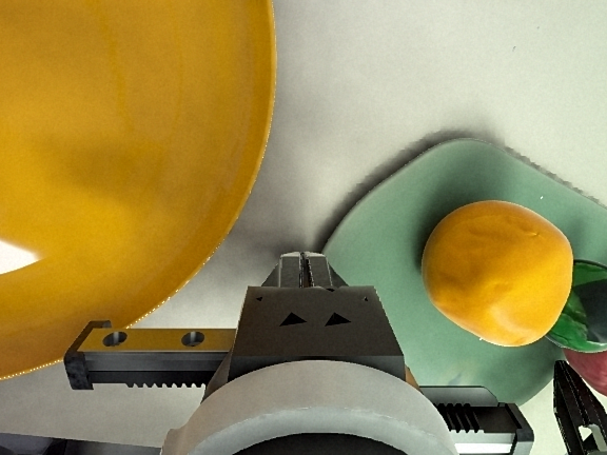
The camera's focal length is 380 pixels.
- Report the depth value at the orange fruit at column 467, row 272.
- 16.9 cm
- Would the surface at column 390, row 294 be farther from the viewpoint than the surface at column 151, row 193? (yes/no)
- yes
- Estimate the camera's range to the surface at column 438, row 263.
- 18.0 cm
